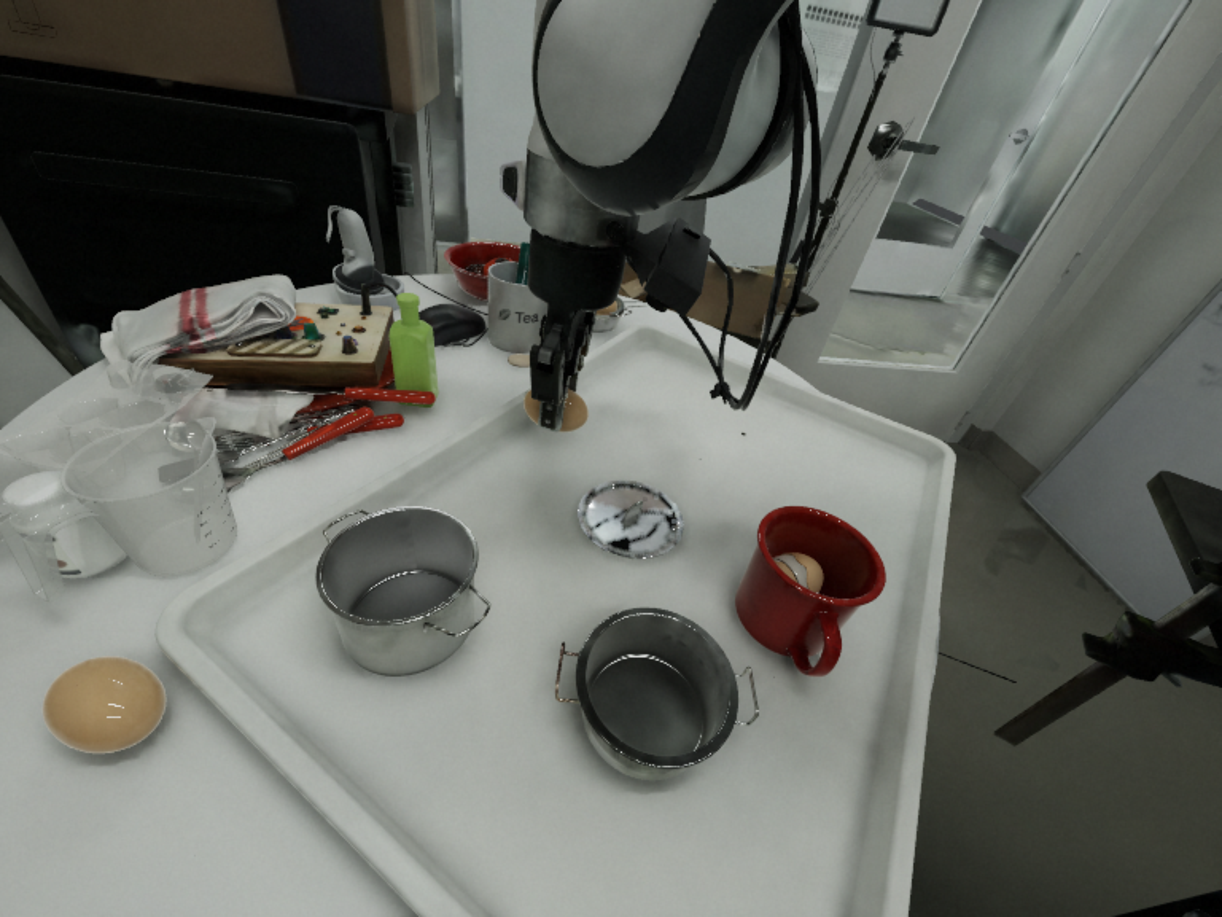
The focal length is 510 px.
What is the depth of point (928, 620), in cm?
40.4
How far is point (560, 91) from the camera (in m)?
0.21
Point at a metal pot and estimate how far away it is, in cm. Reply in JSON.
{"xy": [642, 698], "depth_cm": 34.7}
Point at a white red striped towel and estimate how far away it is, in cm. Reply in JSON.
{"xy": [237, 314], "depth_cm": 50.3}
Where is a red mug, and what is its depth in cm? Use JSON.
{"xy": [848, 556], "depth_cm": 39.5}
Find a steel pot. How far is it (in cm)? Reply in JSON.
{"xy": [427, 596], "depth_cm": 38.4}
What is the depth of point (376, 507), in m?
0.43
